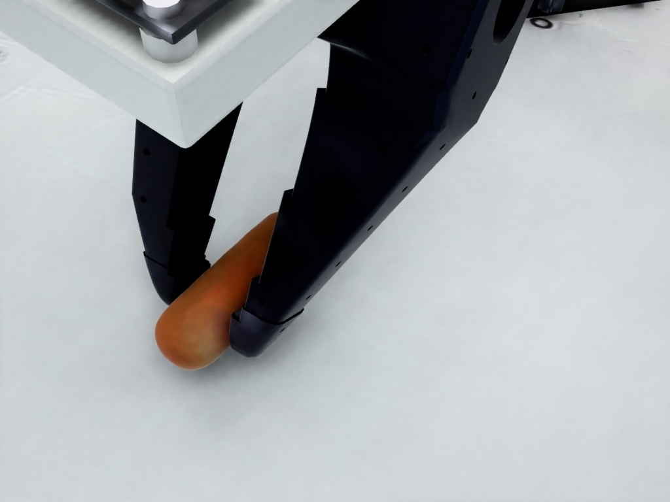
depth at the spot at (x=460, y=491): 5.2 inches
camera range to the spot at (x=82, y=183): 7.5 inches
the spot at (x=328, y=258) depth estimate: 4.5 inches
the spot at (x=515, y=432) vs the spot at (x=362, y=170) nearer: The spot at (x=362, y=170)
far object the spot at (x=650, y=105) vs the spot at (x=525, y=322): The spot at (x=650, y=105)
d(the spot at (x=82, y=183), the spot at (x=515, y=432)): 5.5 inches
